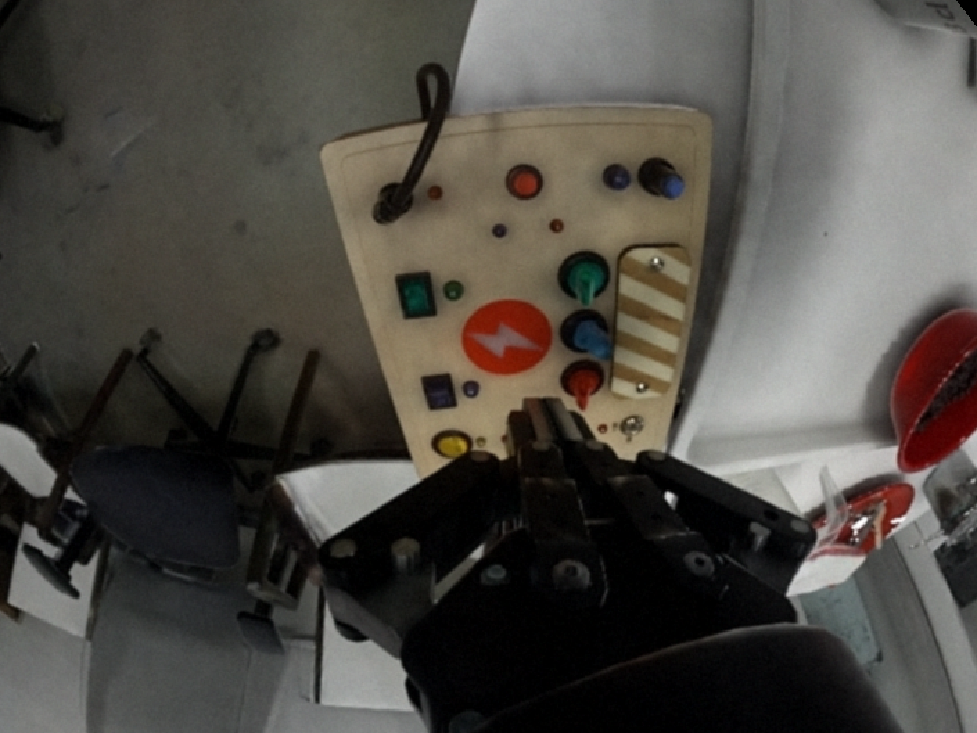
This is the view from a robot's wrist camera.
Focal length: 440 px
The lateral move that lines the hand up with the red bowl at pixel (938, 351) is 297 mm to the right.
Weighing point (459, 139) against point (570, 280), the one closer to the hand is point (570, 280).
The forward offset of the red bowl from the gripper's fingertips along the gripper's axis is 14 mm.
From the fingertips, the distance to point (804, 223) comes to 179 mm.
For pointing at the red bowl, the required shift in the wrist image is up.
